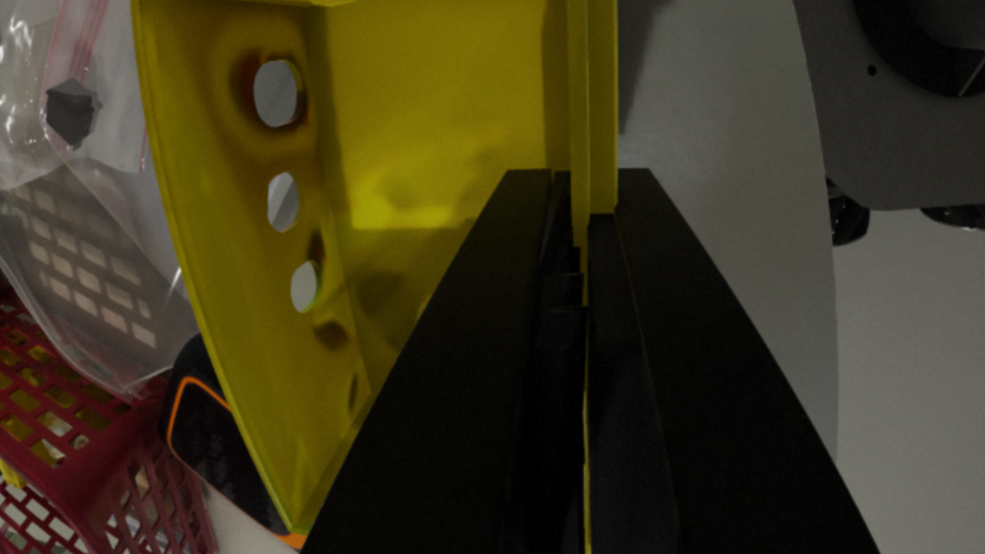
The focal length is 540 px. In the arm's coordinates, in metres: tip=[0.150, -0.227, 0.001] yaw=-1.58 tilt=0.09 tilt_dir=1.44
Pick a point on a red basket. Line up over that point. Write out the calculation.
Red basket: pixel (130, 444)
Where the gripper would land: (599, 164)
Gap right in the picture ≈ -0.183 m
Gap up in the picture ≈ -0.086 m
Picture right, in the arm's axes = (cos(yaw), sin(yaw)) = (cos(-1.58), sin(-1.58)) = (-0.009, -1.000)
Picture up, in the arm's axes = (-sin(yaw), cos(yaw)) = (1.000, -0.009)
Move = gap right × picture right + gap up × picture up = -0.183 × (-0.009, -1.000) + (-0.086) × (1.000, -0.009) = (-0.084, 0.184) m
New position = tip + move = (0.150, -0.227) + (-0.084, 0.184) = (0.066, -0.043) m
Length of the move = √((-0.084)² + 0.184²) = 0.202 m
Lined up before the move (within 0.02 m)? 0.202 ≥ 0.02, so no
